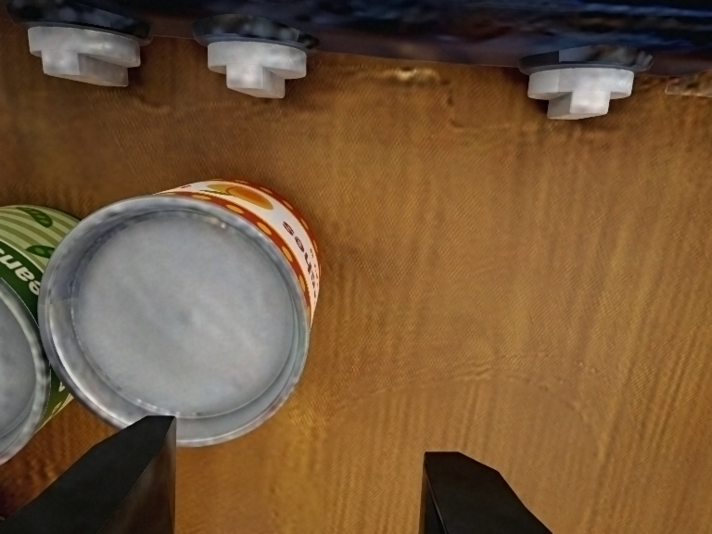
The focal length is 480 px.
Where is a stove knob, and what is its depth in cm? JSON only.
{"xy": [260, 61], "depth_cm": 12.7}
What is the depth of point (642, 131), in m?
0.161
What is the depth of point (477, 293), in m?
0.176
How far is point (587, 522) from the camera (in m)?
0.202
